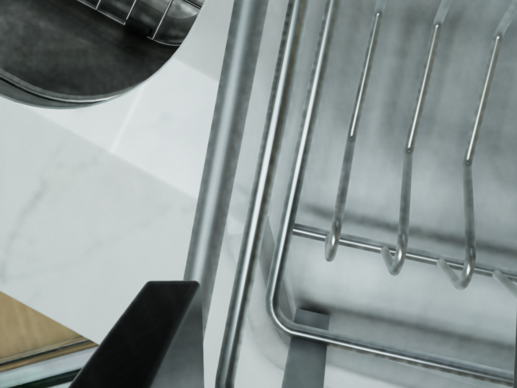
<question>Please check if the fingers are aligned to the metal dish rack @ [315, 340] within 0.038 m. Return a boolean.</question>
<answer>False</answer>
<question>Determine the vertical component, in the gripper camera image, of the sink grid @ [133, 26]'s offset from the gripper's pointing line. [meters] Reply in plain English.</question>
<answer>Estimate: 0.081 m up.</answer>
<question>Tell me the along-axis distance from the gripper's tips to the sink grid @ [133, 26]. [meters] Reply in plain English.</question>
<answer>0.408 m along the approach axis.</answer>
<question>how do i move the hand so it points straight at the spot at [0, 150], left/right and up/down
[meters] Reply in plain English.</question>
<answer>Approximately 0.149 m left and 0.004 m up.</answer>
<question>Give the horizontal offset in the image from the fingertips to the sink grid @ [133, 26]. [meters] Reply in plain English.</question>
<answer>Best guess: 0.142 m left.</answer>
